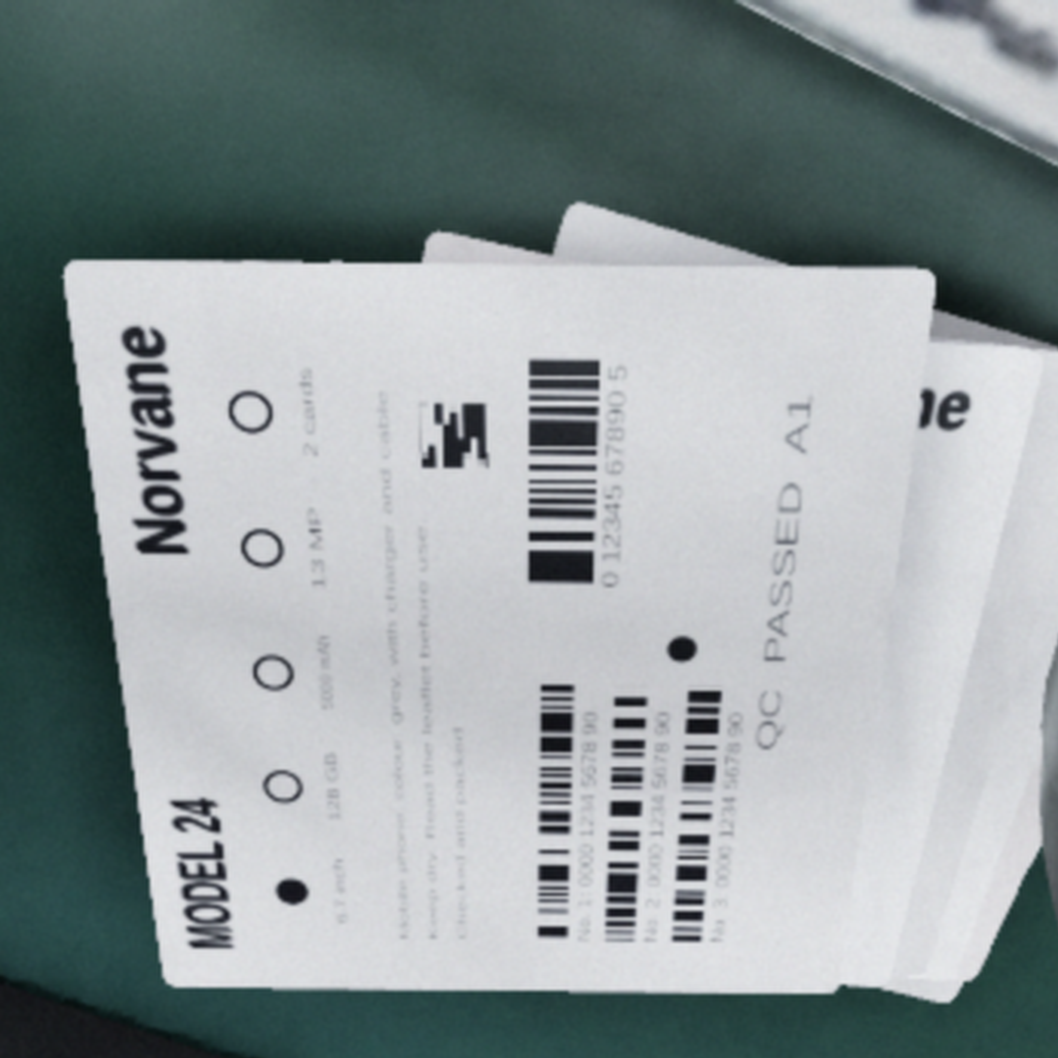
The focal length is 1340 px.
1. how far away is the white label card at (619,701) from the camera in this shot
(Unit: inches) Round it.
About 5 in from the camera.
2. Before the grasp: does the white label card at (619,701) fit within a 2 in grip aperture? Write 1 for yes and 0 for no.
0
